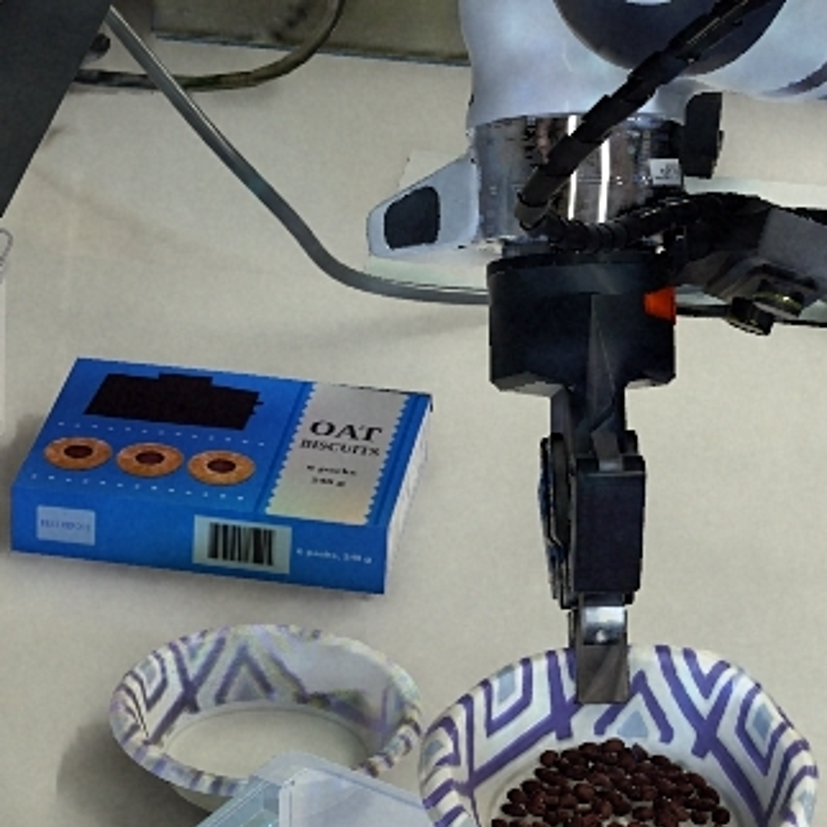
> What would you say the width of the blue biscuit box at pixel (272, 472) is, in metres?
The width across the blue biscuit box at pixel (272, 472) works out to 0.20 meters.
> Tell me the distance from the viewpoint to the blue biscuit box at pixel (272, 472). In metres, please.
The depth at the blue biscuit box at pixel (272, 472) is 2.09 meters.
